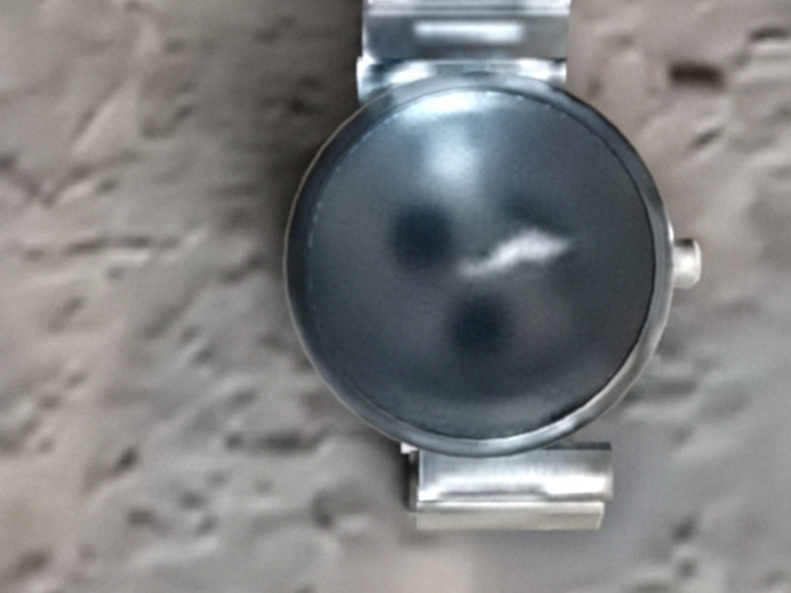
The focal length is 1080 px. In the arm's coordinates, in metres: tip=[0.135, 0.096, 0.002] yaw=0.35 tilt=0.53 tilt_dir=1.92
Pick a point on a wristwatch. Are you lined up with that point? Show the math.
Wristwatch: pixel (491, 270)
Spot straight below the gripper: (482, 337)
Offset right in the image ~ 0.001 m
Offset up in the image ~ 0.008 m
Image right, in the arm's axes = (cos(yaw), sin(yaw)) = (cos(0.35), sin(0.35)) = (0.939, 0.343)
Image up, in the arm's axes = (-sin(yaw), cos(yaw)) = (-0.343, 0.939)
Move = offset right * image right + offset up * image up = 0.001 * (0.939, 0.343) + 0.008 * (-0.343, 0.939) = (-0.002, 0.008) m
New position = tip + move = (0.135, 0.096) + (-0.002, 0.008) = (0.133, 0.104) m
Length of the move = sqrt((-0.002)**2 + 0.008**2) = 0.008 m
Lined up (within 0.02 m)? 0.008 < 0.02, so yes
